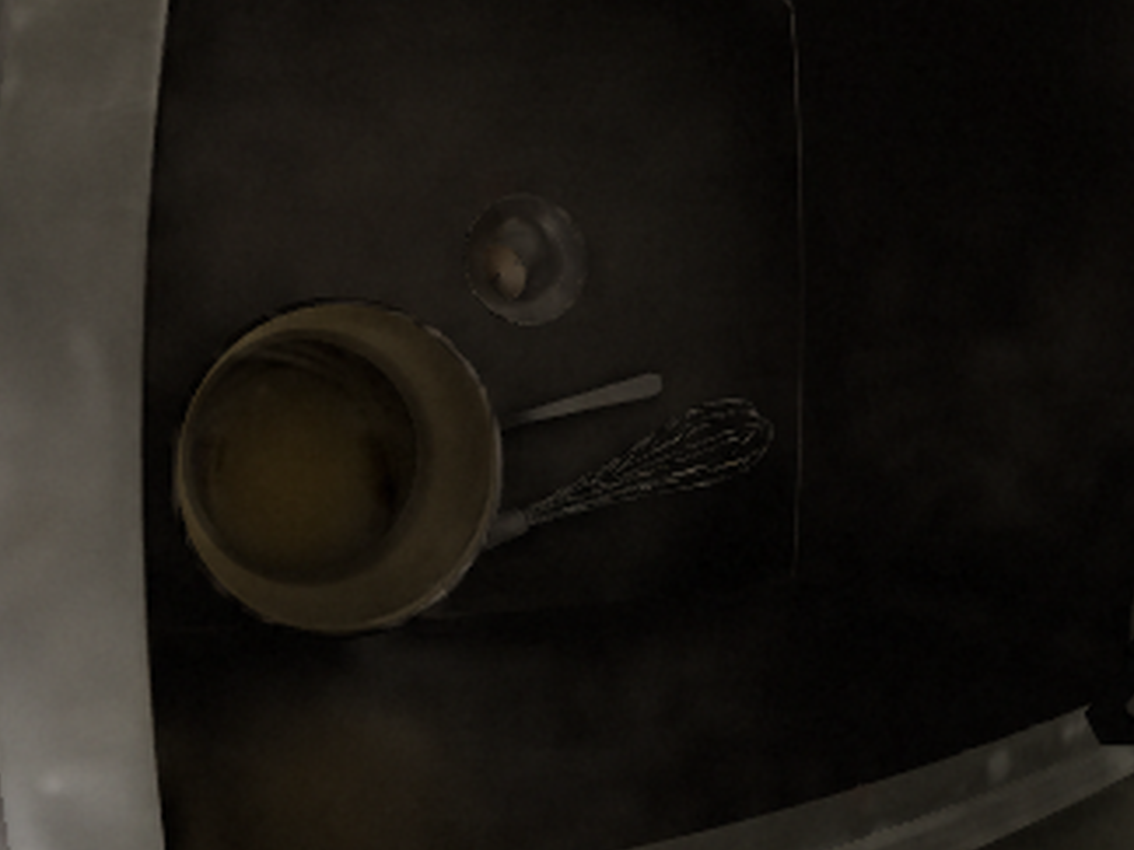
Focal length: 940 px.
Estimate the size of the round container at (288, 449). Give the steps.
Real size: about 18.0 cm
Edges: (336, 297), (336, 639)
Size in pixels = 639 - 297 = 342 px
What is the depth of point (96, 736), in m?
0.229
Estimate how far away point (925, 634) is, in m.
0.564
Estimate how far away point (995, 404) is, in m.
0.560
